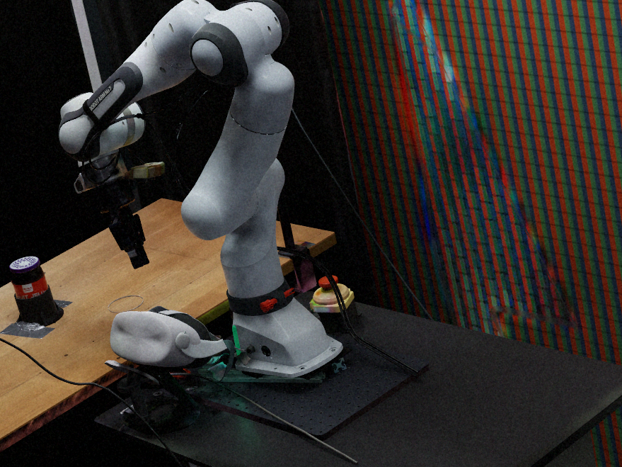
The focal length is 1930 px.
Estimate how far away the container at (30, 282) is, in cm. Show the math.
Real size ≈ 7.1 cm
Endpoints: (14, 287), (45, 278)
Size in pixels = √((45 − 14)² + (287 − 278)²) = 32 px
Depth = focal length × real size ÷ size in pixels = 1930 × 7.1 ÷ 32 = 428.2 cm
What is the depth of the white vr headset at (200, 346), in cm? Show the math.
Real size ≈ 27.8 cm
Endpoints: (111, 326), (249, 357)
Size in pixels = √((249 − 111)² + (357 − 326)²) = 141 px
Depth = focal length × real size ÷ size in pixels = 1930 × 27.8 ÷ 141 = 380.5 cm
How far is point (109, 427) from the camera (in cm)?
372.6
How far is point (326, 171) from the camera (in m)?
4.325
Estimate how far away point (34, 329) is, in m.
4.181
